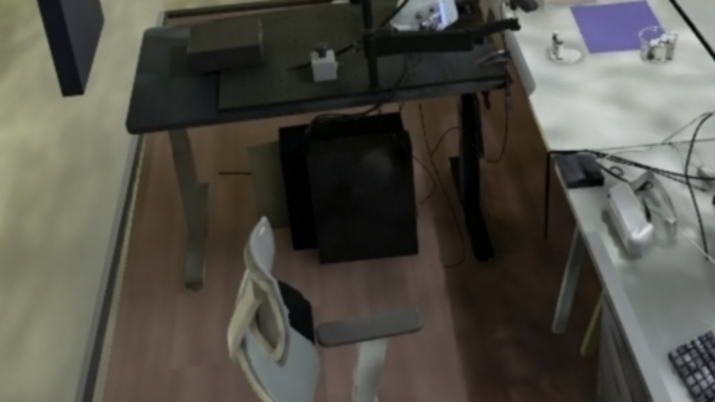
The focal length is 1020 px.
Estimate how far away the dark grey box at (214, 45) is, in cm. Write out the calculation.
Physical span ≈ 24.9 cm
Edges: (187, 49), (262, 40)
Apparent span = √((262 − 187)² + (49 − 40)²) = 76 px
Depth = focal length × physical span ÷ apparent span = 1020 × 24.9 ÷ 76 = 334.2 cm
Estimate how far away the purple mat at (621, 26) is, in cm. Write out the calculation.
Physical span ≈ 26.1 cm
Edges: (579, 30), (659, 23)
Apparent span = √((659 − 579)² + (30 − 23)²) = 80 px
Depth = focal length × physical span ÷ apparent span = 1020 × 26.1 ÷ 80 = 332.8 cm
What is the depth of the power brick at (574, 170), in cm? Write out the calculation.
Physical span ≈ 10.5 cm
Edges: (560, 172), (600, 169)
Apparent span = √((600 − 560)² + (172 − 169)²) = 40 px
Depth = focal length × physical span ÷ apparent span = 1020 × 10.5 ÷ 40 = 267.8 cm
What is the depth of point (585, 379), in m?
3.05
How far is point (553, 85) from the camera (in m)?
3.12
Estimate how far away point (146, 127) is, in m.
3.13
